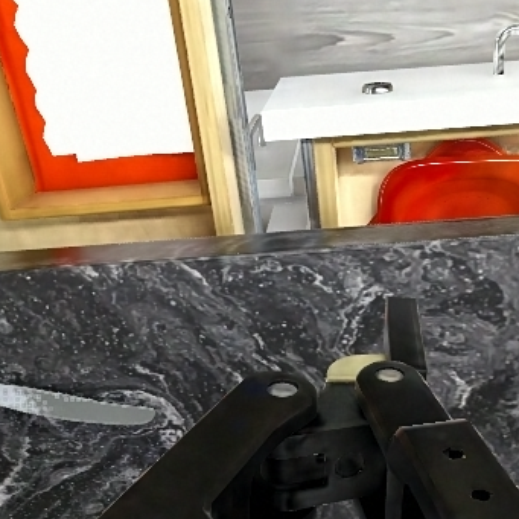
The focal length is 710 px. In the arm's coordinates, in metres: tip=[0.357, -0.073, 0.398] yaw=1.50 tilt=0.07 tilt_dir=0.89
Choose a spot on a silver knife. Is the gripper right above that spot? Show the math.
Silver knife: pixel (60, 410)
Where the gripper would land: (403, 110)
Gap right in the image ≈ -0.222 m
Gap up in the image ≈ -0.196 m
Image right, in the arm's axes = (cos(yaw), sin(yaw)) = (cos(1.50), sin(1.50)) = (0.071, 0.997)
Image up, in the arm's axes = (-sin(yaw), cos(yaw)) = (-0.997, 0.071)
Move = gap right × image right + gap up × image up = -0.222 × (0.071, 0.997) + (-0.196) × (-0.997, 0.071) = (0.180, -0.235) m
Target = tip + move = (0.357, -0.073) + (0.180, -0.235) = (0.537, -0.308) m
Distance to move = √(0.180² + (-0.235)²) = 0.296 m
Lined up (within 0.02 m)? 0.296 ≥ 0.02, so no
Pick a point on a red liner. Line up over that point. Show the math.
Red liner: pixel (148, 166)
Where the gripper would land: (403, 110)
Gap right in the image ≈ -0.189 m
Gap up in the image ≈ -0.067 m
Image right, in the arm's axes = (cos(yaw), sin(yaw)) = (cos(1.50), sin(1.50)) = (0.071, 0.997)
Image up, in the arm's axes = (-sin(yaw), cos(yaw)) = (-0.997, 0.071)
Move = gap right × image right + gap up × image up = -0.189 × (0.071, 0.997) + (-0.067) × (-0.997, 0.071) = (0.053, -0.193) m
Target = tip + move = (0.357, -0.073) + (0.053, -0.193) = (0.410, -0.266) m
Distance to move = √(0.053² + (-0.193)²) = 0.200 m
Lined up before the move (within 0.02 m)? 0.200 ≥ 0.02, so no
